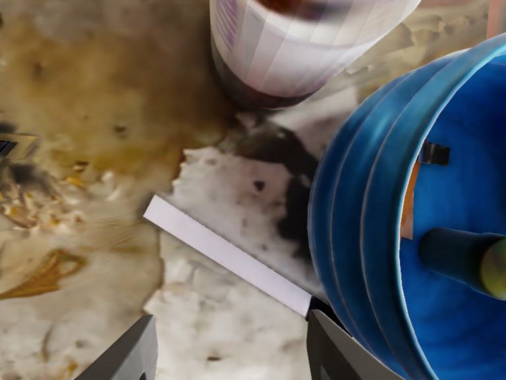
> Are the gripper fingertips closer than 41 cm to the white strip at (285,288)?
A) No
B) Yes
B
> Are the gripper fingertips closer than 5 cm to the surface at (403,356)?
A) No
B) Yes
A
> Are the gripper fingertips closer than 25 cm to the surface at (186,176)?
A) Yes
B) No
A
